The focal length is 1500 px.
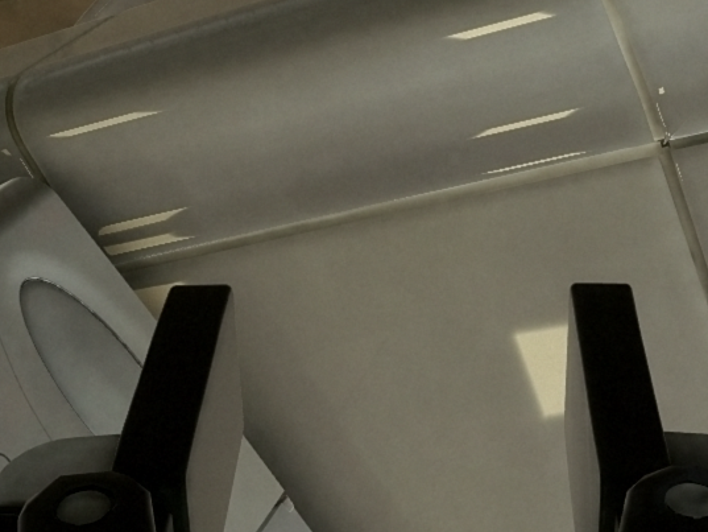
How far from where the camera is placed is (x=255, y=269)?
14.71 inches

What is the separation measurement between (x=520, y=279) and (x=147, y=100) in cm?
9.7

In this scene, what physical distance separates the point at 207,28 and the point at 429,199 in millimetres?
65

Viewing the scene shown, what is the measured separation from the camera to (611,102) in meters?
0.320

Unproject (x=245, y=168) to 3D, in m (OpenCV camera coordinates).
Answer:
(-0.026, -0.023, 0.360)

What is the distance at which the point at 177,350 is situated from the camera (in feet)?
0.528

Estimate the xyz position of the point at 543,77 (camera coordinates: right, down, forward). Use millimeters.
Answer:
(41, -41, 321)

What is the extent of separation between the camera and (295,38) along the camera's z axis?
336mm

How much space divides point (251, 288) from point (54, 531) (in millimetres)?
245

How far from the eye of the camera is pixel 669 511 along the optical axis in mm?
131

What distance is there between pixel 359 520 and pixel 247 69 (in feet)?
0.419

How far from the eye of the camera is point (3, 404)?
0.318 m

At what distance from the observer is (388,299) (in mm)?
363

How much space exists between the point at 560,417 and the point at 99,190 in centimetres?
12.7

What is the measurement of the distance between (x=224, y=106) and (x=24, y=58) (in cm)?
7.9

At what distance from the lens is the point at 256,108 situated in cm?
34.8

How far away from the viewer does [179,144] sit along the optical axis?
1.185 ft

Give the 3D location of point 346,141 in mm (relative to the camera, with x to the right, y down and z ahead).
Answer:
(-2, -29, 346)
